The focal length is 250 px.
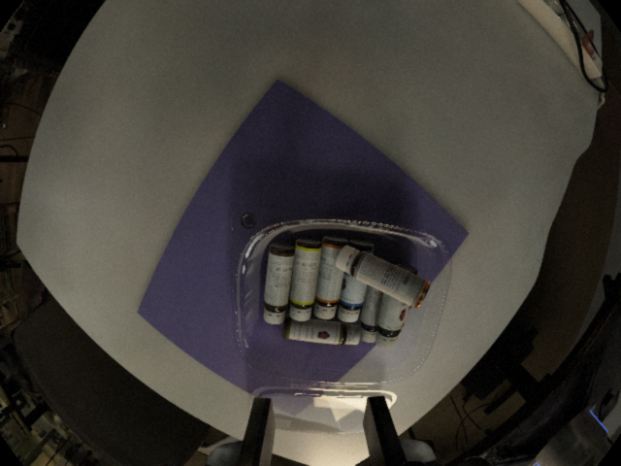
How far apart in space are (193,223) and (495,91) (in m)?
0.38

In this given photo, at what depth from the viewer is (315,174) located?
0.775 ft

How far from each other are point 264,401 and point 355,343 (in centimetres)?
17.0

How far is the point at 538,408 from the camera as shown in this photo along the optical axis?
0.24 m

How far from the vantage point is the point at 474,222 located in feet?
0.79

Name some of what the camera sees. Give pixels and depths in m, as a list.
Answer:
- small white oil bottle [412, 289]: 0.177 m

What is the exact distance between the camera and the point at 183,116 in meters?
0.23

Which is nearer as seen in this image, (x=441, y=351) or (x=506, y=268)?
(x=506, y=268)

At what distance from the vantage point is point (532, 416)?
0.24 metres

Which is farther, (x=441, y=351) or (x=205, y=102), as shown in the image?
(x=441, y=351)

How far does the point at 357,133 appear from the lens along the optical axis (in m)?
0.23

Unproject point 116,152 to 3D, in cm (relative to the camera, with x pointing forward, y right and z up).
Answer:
(23.8, -23.7, 9.8)

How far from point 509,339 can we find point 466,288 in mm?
1118

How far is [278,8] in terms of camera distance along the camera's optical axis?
8.09 inches

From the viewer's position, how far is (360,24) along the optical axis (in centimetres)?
20.8

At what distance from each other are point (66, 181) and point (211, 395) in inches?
14.93

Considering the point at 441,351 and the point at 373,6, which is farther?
the point at 441,351

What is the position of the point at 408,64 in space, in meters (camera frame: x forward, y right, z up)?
(0.214, 0.104, 0.178)
